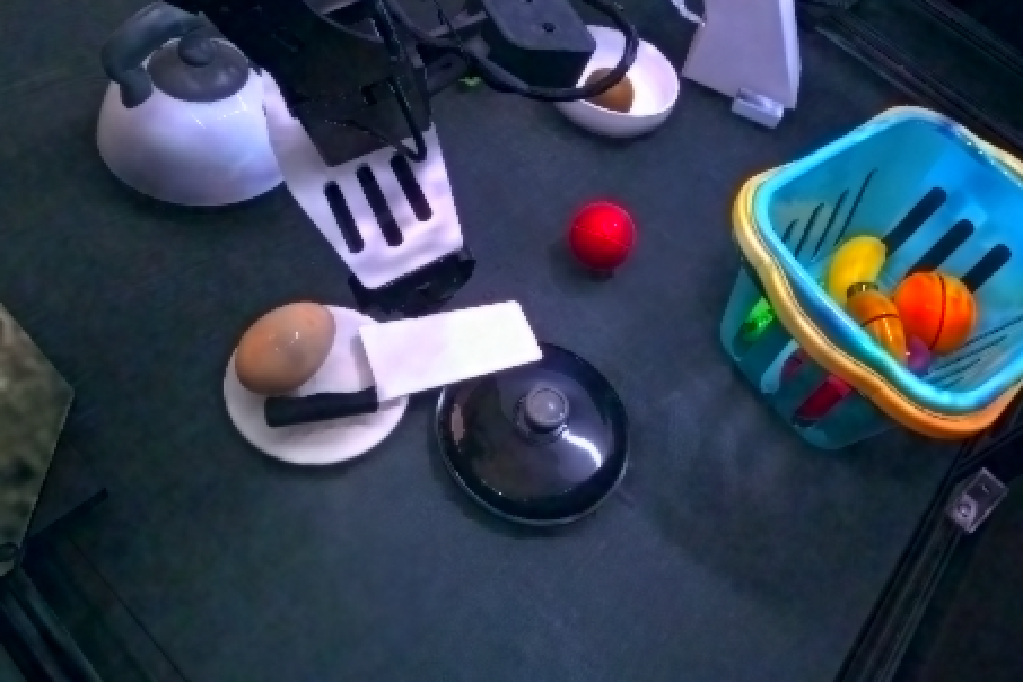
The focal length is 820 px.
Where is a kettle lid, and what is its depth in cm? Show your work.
Pixel: (193, 64)
Edges: (198, 33), (198, 101)
Size in pixels = 101 - 33 = 68 px
True size ≈ 4.0 cm
Depth = focal length * true size / size in pixels = 820 * 4.0 / 68 = 48.2 cm
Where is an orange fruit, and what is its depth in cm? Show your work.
Pixel: (963, 305)
Edges: (949, 354), (958, 280)
Size in pixels = sqrt((958 - 949)^2 + (354 - 280)^2) = 75 px
True size ≈ 5.4 cm
Depth = focal length * true size / size in pixels = 820 * 5.4 / 75 = 59.0 cm
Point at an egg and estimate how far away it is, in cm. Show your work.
Pixel: (292, 330)
Edges: (245, 388), (326, 307)
Size in pixels = sqrt((326 - 245)^2 + (388 - 307)^2) = 115 px
True size ≈ 6.1 cm
Depth = focal length * true size / size in pixels = 820 * 6.1 / 115 = 43.5 cm
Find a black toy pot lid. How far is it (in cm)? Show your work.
Pixel: (545, 457)
Edges: (454, 481), (620, 401)
Size in pixels = sqrt((620 - 454)^2 + (481 - 401)^2) = 184 px
True size ≈ 11.3 cm
Depth = focal length * true size / size in pixels = 820 * 11.3 / 184 = 50.4 cm
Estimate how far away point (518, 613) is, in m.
0.426
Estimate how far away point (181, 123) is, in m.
0.485
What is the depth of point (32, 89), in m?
0.546
